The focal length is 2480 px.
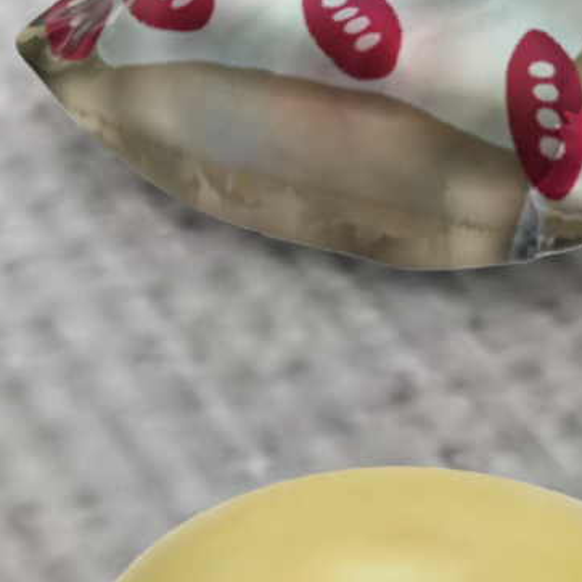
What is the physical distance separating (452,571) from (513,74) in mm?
136

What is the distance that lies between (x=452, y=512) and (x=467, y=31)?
0.130 m

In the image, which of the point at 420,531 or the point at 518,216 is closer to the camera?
the point at 420,531

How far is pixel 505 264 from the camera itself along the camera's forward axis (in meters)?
0.310

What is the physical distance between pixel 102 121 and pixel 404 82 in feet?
0.161

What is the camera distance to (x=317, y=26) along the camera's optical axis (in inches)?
12.07

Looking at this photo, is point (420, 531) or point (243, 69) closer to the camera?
point (420, 531)

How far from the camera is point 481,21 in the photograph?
30.3 centimetres

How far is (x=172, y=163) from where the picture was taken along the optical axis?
1.062 feet

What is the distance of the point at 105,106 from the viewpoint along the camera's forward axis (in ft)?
1.071

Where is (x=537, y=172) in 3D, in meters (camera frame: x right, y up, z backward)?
(0.030, 0.014, -0.299)

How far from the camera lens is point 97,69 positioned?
1.067 feet

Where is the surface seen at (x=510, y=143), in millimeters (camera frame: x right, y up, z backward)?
(27, 18, -299)

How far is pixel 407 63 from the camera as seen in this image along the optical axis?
0.300 m

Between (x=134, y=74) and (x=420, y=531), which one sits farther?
(x=134, y=74)

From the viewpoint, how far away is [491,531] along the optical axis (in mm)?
180

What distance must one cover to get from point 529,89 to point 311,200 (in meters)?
0.032

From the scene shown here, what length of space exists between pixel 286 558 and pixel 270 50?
0.452 feet

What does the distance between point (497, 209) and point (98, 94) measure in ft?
0.191

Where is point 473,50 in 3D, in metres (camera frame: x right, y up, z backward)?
(0.022, 0.029, -0.302)

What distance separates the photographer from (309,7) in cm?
30.8
